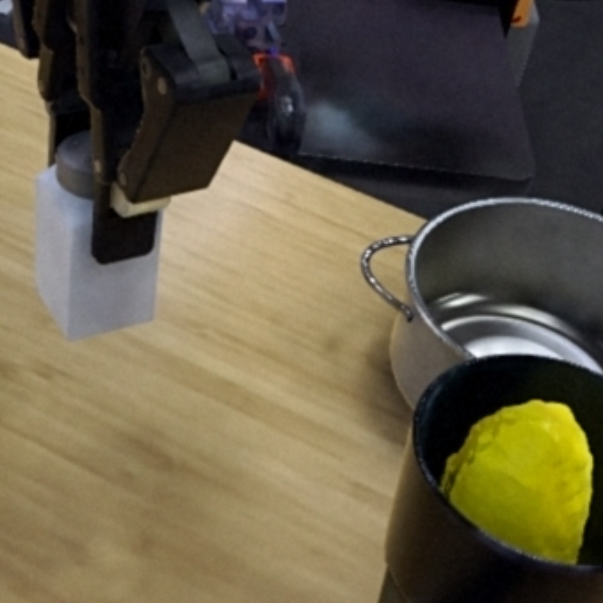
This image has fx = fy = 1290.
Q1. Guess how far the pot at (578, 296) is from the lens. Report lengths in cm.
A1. Approx. 59.3 centimeters.

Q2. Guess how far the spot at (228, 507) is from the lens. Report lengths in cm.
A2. Approx. 48.7 centimeters.

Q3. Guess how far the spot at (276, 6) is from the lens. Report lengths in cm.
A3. Approx. 86.0 centimeters.

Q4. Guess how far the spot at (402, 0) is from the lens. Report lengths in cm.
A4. Approx. 99.7 centimeters.

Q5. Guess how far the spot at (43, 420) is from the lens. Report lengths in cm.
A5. Approx. 50.3 centimeters.

